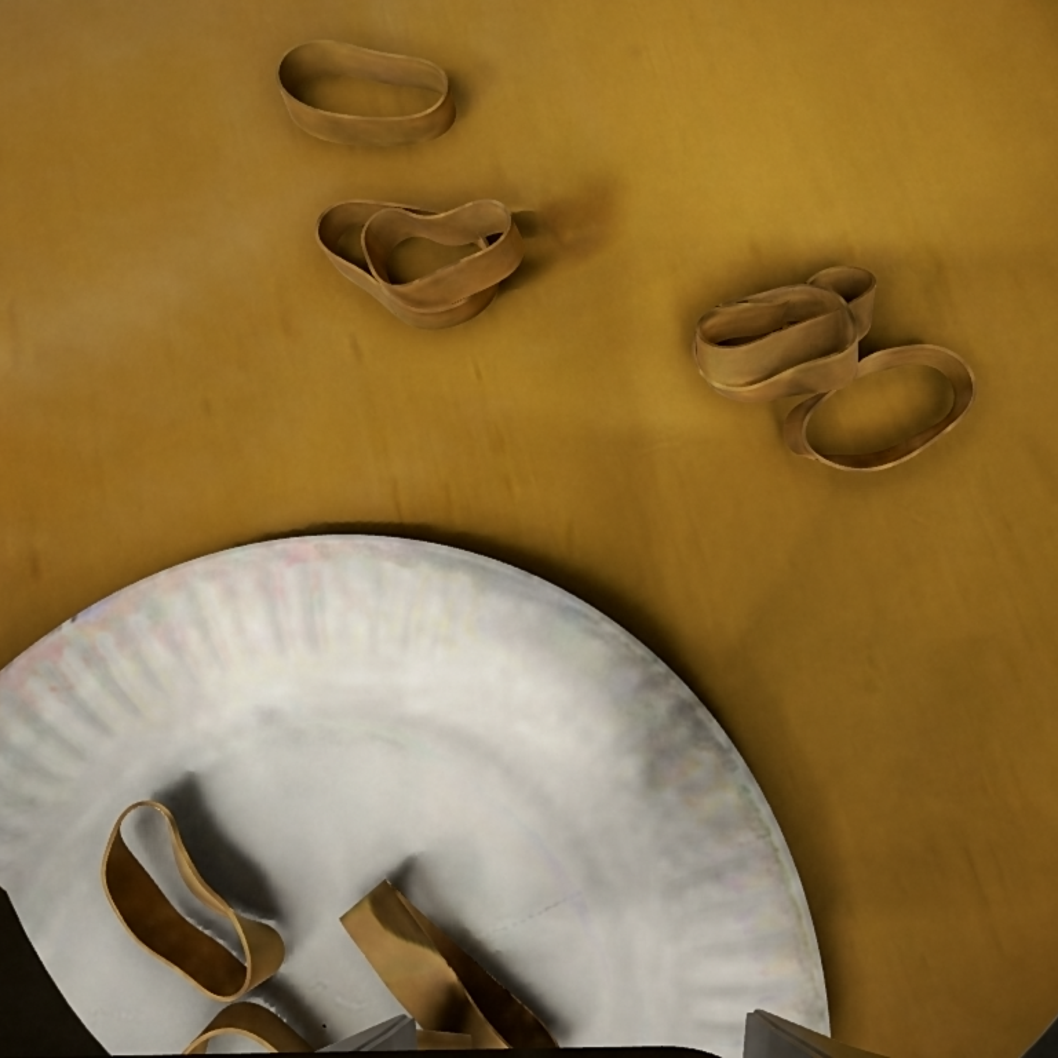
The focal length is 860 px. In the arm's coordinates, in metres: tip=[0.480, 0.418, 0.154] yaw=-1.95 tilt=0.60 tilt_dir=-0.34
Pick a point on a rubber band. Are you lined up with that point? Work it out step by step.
Rubber band: pixel (218, 977)
Going straight down, the gripper lands at: (587, 952)
Offset right in the picture ≈ -0.082 m
Offset up in the picture ≈ -0.003 m
Picture right, in the arm's axes = (cos(yaw), sin(yaw)) = (cos(-1.95), sin(-1.95)) = (-0.370, -0.929)
Picture up, in the arm's axes = (-sin(yaw), cos(yaw)) = (0.929, -0.370)
Move = offset right · picture right + offset up · picture up = -0.082 · (-0.370, -0.929) + (-0.003) · (0.929, -0.370) = (0.028, 0.077) m
Target = tip + move = (0.480, 0.418) + (0.028, 0.077) = (0.508, 0.495) m
Length of the move = √(0.028² + 0.077²) = 0.082 m
Lined up (within 0.02 m)? 0.082 ≥ 0.02, so no
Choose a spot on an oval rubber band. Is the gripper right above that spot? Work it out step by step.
Oval rubber band: pixel (854, 464)
Going straight down, the gripper lands at: (587, 952)
Offset right in the picture ≈ 0.071 m
Offset up in the picture ≈ 0.117 m
Picture right, in the arm's axes = (cos(yaw), sin(yaw)) = (cos(-1.95), sin(-1.95)) = (-0.370, -0.929)
Picture up, in the arm's axes = (-sin(yaw), cos(yaw)) = (0.929, -0.370)
Move = offset right · picture right + offset up · picture up = 0.071 · (-0.370, -0.929) + 0.117 · (0.929, -0.370) = (0.082, -0.109) m
Target = tip + move = (0.480, 0.418) + (0.082, -0.109) = (0.562, 0.309) m
Length of the move = √(0.082² + (-0.109)²) = 0.136 m
Lined up (within 0.02 m)? 0.136 ≥ 0.02, so no
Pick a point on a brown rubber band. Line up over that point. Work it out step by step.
Brown rubber band: pixel (329, 127)
Going straight down, the gripper lands at: (587, 952)
Offset right in the picture ≈ -0.075 m
Offset up in the picture ≈ 0.223 m
Picture right, in the arm's axes = (cos(yaw), sin(yaw)) = (cos(-1.95), sin(-1.95)) = (-0.370, -0.929)
Picture up, in the arm's axes = (-sin(yaw), cos(yaw)) = (0.929, -0.370)
Move = offset right · picture right + offset up · picture up = -0.075 · (-0.370, -0.929) + 0.223 · (0.929, -0.370) = (0.235, -0.013) m
Target = tip + move = (0.480, 0.418) + (0.235, -0.013) = (0.715, 0.405) m
Length of the move = √(0.235² + (-0.013)²) = 0.235 m
Lined up already (within 0.02 m)? 0.235 ≥ 0.02, so no
